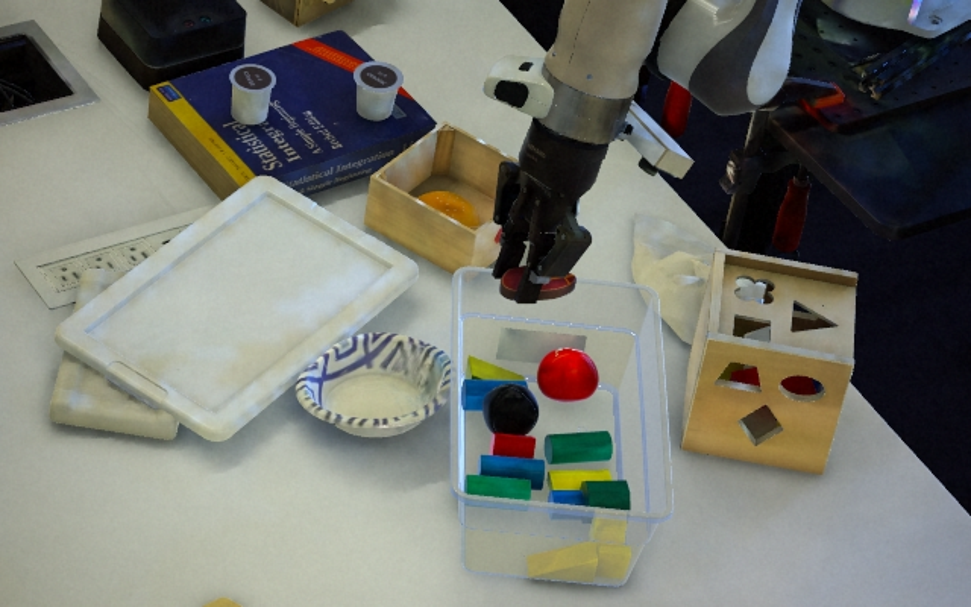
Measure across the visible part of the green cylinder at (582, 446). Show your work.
True span ≈ 6.4 cm
Edges: (545, 449), (612, 445)
Span in pixels = √((612 - 545)² + (449 - 445)²) = 67 px
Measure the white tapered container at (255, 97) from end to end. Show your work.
True span ≈ 6.2 cm
Edges: (252, 63), (252, 124)
Span in pixels = 124 - 63 = 61 px
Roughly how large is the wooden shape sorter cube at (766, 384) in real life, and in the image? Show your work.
True span ≈ 19.8 cm
Edges: (753, 462), (789, 261)
Span in pixels = √((789 - 753)² + (462 - 261)²) = 204 px
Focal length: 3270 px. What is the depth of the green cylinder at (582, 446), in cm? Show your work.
Depth = focal length · true span / span in pixels = 3270 · 6.4 / 67 = 312.4 cm
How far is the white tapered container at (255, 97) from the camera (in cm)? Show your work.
Depth = focal length · true span / span in pixels = 3270 · 6.2 / 61 = 332.4 cm
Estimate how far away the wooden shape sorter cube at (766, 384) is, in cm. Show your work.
Depth = focal length · true span / span in pixels = 3270 · 19.8 / 204 = 317.4 cm
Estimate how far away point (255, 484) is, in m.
3.02
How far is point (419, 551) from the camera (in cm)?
298.4
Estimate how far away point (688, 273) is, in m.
3.28
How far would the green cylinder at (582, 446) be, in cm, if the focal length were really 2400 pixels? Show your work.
Depth = focal length · true span / span in pixels = 2400 · 6.4 / 67 = 229.3 cm
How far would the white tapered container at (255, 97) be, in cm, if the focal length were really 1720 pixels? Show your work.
Depth = focal length · true span / span in pixels = 1720 · 6.2 / 61 = 174.8 cm
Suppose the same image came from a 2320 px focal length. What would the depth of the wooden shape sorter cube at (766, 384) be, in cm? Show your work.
Depth = focal length · true span / span in pixels = 2320 · 19.8 / 204 = 225.2 cm
